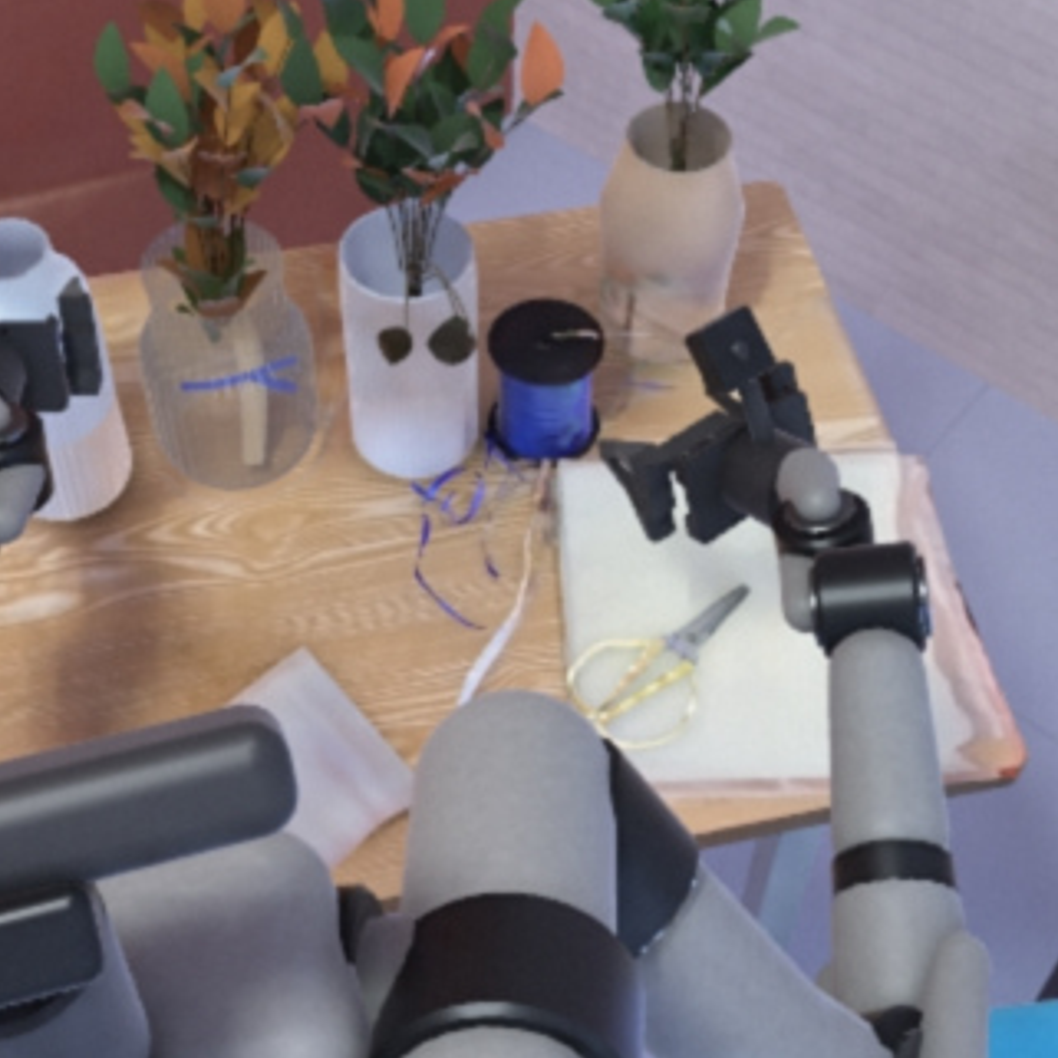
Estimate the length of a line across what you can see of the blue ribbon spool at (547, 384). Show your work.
True size: about 12.6 cm
Edges: (547, 296), (547, 460)
Size in the image = 460 - 296 = 164 px
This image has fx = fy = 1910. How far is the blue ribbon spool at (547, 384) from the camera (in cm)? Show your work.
Depth = focal length * true size / size in the image = 1910 * 12.6 / 164 = 146.7 cm
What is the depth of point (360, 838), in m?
1.271
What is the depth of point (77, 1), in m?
1.958
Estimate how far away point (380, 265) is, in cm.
139.7
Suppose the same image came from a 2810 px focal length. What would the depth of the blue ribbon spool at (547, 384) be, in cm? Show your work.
Depth = focal length * true size / size in the image = 2810 * 12.6 / 164 = 215.9 cm
